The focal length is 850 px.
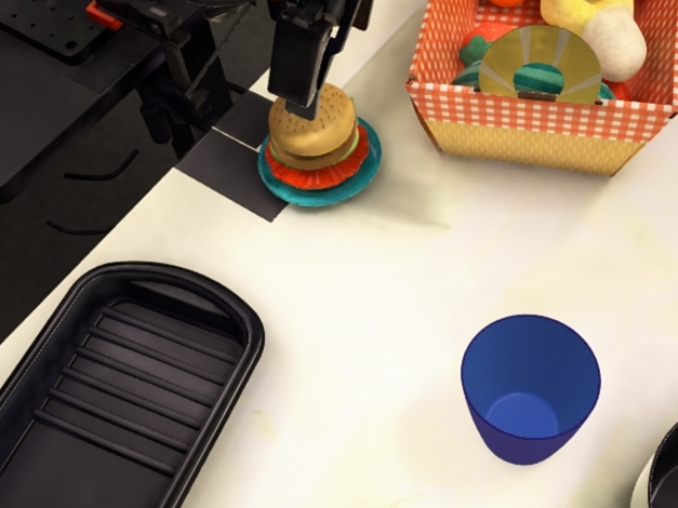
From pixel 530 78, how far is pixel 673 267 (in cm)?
16.7

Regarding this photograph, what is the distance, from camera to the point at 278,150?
25.10 inches

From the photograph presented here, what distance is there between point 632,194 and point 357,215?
20.7 cm

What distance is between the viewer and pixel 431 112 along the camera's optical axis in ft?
2.013

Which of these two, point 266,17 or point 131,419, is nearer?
point 131,419

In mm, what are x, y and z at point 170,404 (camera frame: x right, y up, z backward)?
(-115, -103, -577)

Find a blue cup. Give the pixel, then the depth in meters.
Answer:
(527, 416), 0.544 meters

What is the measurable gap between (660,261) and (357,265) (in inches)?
8.49

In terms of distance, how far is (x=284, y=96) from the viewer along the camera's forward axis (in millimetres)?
511

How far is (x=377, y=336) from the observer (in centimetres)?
59.1

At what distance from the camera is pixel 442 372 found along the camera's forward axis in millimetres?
570

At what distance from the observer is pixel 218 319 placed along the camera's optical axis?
59.2 cm

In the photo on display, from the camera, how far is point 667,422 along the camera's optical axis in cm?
53.3

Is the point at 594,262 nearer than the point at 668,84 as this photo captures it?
No

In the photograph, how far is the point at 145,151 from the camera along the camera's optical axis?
1774 mm

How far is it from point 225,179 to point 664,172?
341 millimetres

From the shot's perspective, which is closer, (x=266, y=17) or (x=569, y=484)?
(x=569, y=484)

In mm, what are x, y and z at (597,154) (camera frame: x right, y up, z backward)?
(188, 73, -616)
